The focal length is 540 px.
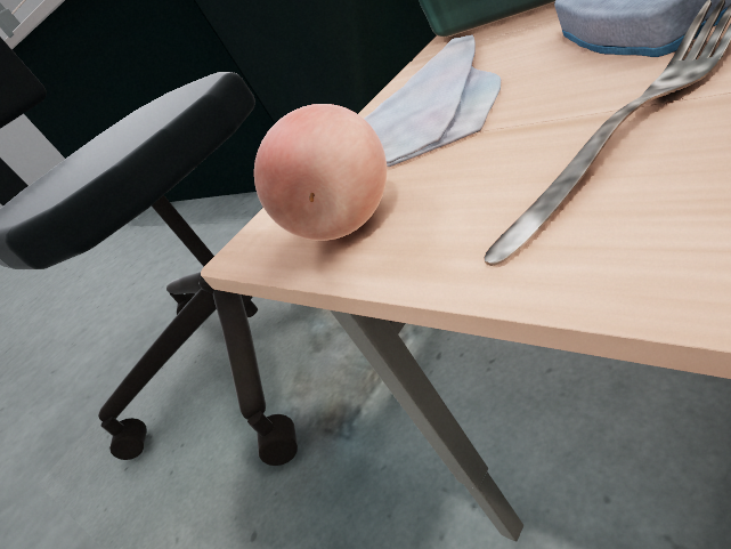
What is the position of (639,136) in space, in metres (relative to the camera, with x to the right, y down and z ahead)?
(0.130, -0.066, 0.249)

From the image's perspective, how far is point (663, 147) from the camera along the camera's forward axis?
23.4 cm

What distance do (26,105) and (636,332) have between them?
1.23 m

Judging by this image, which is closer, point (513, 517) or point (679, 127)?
point (679, 127)

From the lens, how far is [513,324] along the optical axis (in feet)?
0.67

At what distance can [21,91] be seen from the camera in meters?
1.06

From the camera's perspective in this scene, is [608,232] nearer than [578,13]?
Yes

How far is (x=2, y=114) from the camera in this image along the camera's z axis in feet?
3.36

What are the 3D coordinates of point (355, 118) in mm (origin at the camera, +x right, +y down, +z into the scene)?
(-5, -85, 290)

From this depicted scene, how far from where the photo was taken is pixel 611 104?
283 millimetres

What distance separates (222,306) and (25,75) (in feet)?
2.02

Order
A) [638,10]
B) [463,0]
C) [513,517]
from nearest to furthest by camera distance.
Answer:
1. [638,10]
2. [463,0]
3. [513,517]

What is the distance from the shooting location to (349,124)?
0.923 ft

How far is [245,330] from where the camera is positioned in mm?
946

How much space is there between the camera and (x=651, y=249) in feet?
0.64

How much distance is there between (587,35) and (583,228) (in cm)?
18.4

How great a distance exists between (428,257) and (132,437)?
95.7 centimetres
